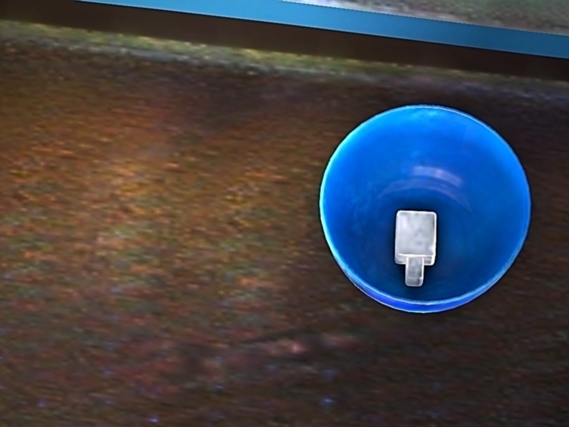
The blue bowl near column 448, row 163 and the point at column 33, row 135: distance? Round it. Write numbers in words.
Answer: Eighteen centimetres.
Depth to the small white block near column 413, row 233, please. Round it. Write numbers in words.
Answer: Ninety-seven centimetres.
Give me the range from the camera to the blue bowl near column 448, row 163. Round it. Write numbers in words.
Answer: Ninety-eight centimetres.
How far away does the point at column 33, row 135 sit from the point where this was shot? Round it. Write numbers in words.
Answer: One hundred centimetres.
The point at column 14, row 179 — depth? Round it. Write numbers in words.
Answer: Ninety-nine centimetres.
